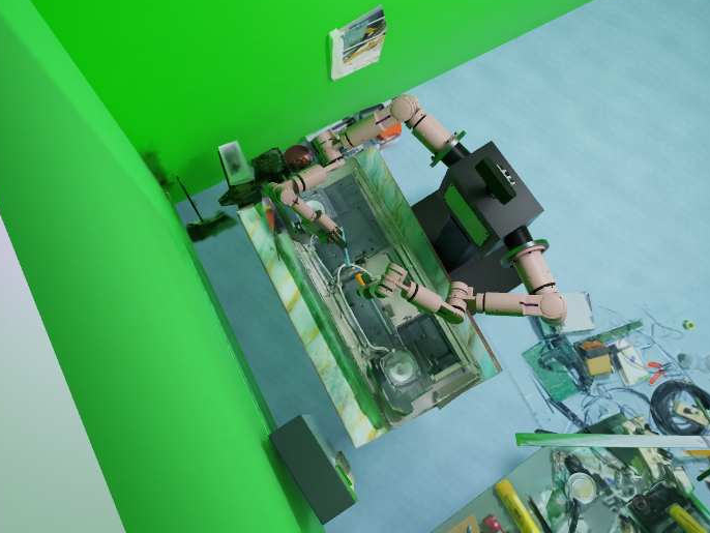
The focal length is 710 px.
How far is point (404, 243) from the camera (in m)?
2.70
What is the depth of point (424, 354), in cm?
253.7
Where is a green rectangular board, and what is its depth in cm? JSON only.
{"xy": [565, 383], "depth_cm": 337.9}
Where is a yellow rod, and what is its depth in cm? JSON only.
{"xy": [522, 522], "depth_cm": 286.8}
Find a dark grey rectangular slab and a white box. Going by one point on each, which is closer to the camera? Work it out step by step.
Dark grey rectangular slab: pixel (322, 486), depth ~ 221.5 cm
White box: pixel (232, 164), depth ~ 304.4 cm
Compare the depths: 221.5 < 304.4
Closer to the camera: dark grey rectangular slab
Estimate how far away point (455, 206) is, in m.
2.48
